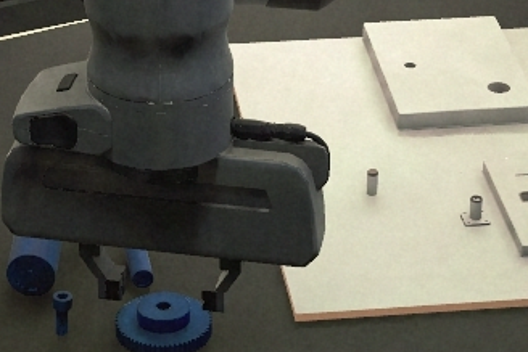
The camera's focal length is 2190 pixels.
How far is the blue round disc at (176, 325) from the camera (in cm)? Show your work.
Physical span ≈ 6.3 cm
Edges: (114, 325), (212, 325)
Span in pixels = 212 - 114 = 98 px
Distance from the camera = focal length × physical span / span in pixels = 2190 × 6.3 / 98 = 140.8 cm
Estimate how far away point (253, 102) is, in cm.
165.7
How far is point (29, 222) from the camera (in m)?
1.37
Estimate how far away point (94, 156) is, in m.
1.32
